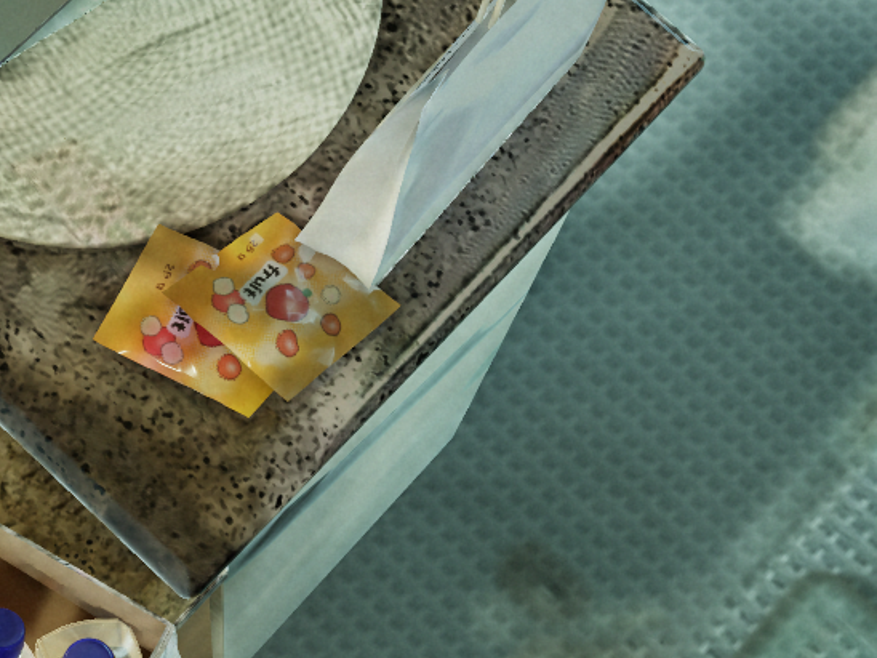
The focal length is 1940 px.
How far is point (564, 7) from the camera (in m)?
1.08
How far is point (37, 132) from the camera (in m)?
1.23
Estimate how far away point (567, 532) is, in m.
2.17
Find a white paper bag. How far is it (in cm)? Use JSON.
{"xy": [360, 228], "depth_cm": 119.7}
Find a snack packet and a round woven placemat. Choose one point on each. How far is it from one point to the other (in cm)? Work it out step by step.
Snack packet: pixel (296, 317), depth ≈ 118.4 cm
Round woven placemat: pixel (261, 74), depth ≈ 125.2 cm
Gap in the image plane ≈ 16.0 cm
Depth gap = 125.2 − 118.4 = 6.8 cm
Straight-line distance = √(gap in the image plane² + depth gap²) = √(16.0² + 6.8²) = 17.4 cm
